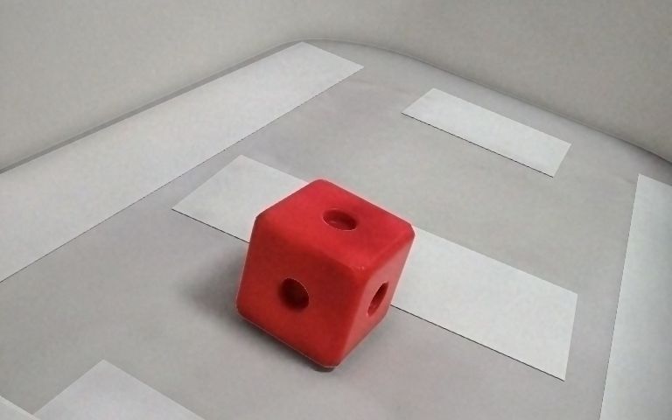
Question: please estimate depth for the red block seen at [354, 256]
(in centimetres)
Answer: 18.2

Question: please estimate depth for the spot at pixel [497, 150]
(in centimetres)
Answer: 34.4

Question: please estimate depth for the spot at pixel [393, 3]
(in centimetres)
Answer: 41.6

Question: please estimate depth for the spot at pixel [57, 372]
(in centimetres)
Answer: 17.4

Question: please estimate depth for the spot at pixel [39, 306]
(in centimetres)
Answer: 19.0

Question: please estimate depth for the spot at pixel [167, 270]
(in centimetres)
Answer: 21.5

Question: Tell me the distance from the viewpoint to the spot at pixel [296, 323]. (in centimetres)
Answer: 19.3

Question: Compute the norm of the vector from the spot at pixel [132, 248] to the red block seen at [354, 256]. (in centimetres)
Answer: 7.4

